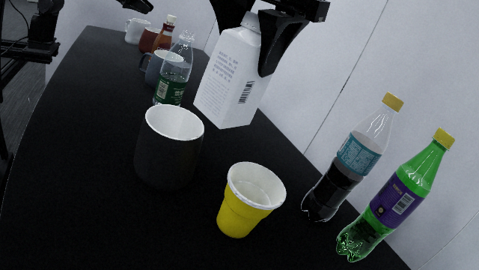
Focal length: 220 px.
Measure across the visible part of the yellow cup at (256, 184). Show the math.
Physical span ≈ 7.2 cm
Edge pixels: (229, 171), (285, 199)
Span in the image = √((285 − 229)² + (199 − 171)²) = 63 px
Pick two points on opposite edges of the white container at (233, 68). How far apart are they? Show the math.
Physical span ≈ 7.1 cm
Edge pixels: (210, 58), (267, 84)
Span in the image = √((267 − 210)² + (84 − 58)²) = 63 px
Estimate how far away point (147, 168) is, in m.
0.253
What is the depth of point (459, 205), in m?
0.267
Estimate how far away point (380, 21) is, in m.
0.428
